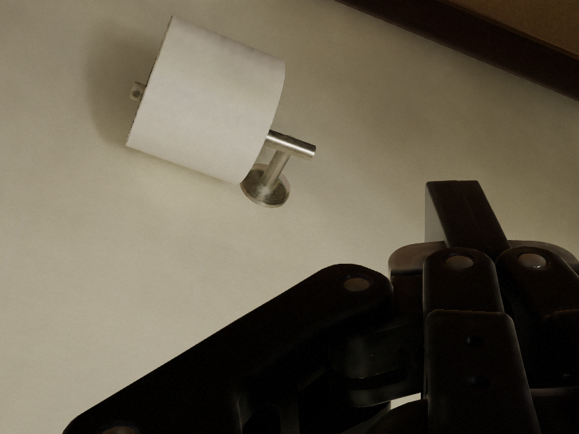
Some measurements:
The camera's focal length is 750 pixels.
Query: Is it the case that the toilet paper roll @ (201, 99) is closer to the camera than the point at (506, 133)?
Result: Yes
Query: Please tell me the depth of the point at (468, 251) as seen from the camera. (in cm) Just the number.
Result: 12.9
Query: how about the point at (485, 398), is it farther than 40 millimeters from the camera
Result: Yes
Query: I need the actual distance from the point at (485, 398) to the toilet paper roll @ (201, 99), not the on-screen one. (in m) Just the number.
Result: 0.535
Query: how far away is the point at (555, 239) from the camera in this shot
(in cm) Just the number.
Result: 85.7
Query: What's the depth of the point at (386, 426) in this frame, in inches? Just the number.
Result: 3.8
